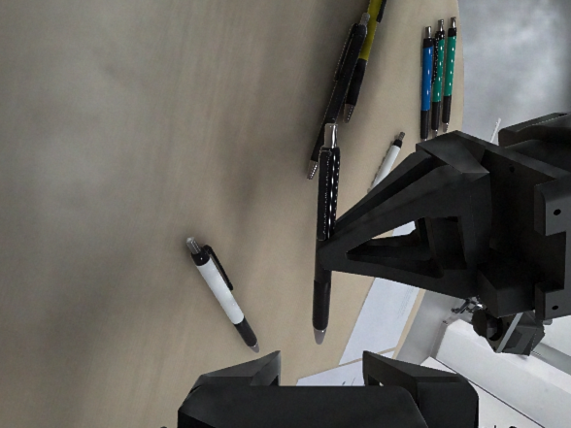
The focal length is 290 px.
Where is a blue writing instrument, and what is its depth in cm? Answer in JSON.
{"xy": [425, 80], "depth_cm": 34.4}
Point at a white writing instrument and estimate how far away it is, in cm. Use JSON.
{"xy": [244, 327], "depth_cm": 24.4}
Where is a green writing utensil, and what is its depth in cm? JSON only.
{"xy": [446, 116], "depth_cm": 41.4}
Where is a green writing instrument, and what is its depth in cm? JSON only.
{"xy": [438, 79], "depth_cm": 36.3}
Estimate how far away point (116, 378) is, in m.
0.189
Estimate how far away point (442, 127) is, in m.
0.436
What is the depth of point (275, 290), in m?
0.276
